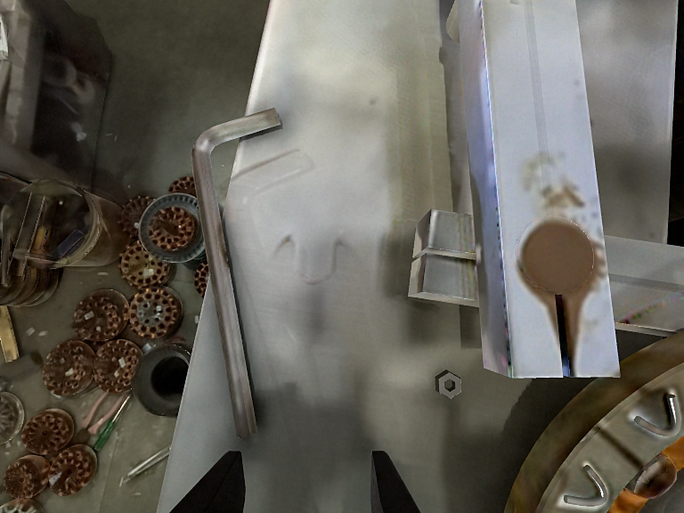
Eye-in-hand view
What's the distance to the white metal bar near <573, 279> from the camera position?
a. 0.841 m b. 0.099 m c. 0.203 m d. 0.413 m
b.
What's the distance to the perforated disc near <112, 307> from the camera position?
a. 1.834 m b. 0.924 m c. 1.302 m d. 0.656 m
b.
What's the distance to the large allen key from the camera position?
a. 0.152 m b. 0.288 m
a.
